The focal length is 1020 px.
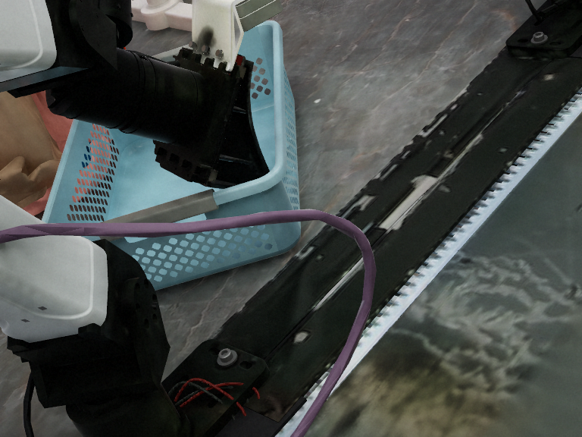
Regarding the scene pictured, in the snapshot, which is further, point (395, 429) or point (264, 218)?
point (395, 429)

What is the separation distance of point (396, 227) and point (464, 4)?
0.391 metres

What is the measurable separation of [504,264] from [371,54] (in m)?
0.413

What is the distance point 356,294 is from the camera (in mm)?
769

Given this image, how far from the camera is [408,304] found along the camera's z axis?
2.448 feet

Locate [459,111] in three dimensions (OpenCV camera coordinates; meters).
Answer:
(0.155, -0.098, 0.931)

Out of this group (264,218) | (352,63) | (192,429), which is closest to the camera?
(264,218)

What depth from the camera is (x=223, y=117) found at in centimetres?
76.0

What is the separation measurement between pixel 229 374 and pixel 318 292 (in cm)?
10.4

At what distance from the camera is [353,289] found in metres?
0.775

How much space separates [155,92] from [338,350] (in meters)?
0.227

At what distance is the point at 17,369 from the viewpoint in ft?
2.792

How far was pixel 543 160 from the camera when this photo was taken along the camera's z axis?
0.826 m

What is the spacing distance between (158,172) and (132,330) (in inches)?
16.49

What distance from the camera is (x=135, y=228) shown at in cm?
55.3

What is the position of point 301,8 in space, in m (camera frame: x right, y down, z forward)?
(0.014, -0.258, 1.250)

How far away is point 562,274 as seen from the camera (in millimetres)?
713

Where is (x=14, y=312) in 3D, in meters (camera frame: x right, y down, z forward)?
(-0.157, 0.053, 0.574)

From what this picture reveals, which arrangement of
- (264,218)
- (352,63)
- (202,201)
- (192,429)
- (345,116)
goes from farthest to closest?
1. (352,63)
2. (345,116)
3. (202,201)
4. (192,429)
5. (264,218)

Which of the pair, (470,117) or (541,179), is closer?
(541,179)

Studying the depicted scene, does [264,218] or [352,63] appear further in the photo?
[352,63]

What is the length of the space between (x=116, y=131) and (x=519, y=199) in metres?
0.466

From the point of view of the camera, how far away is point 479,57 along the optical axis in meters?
1.008
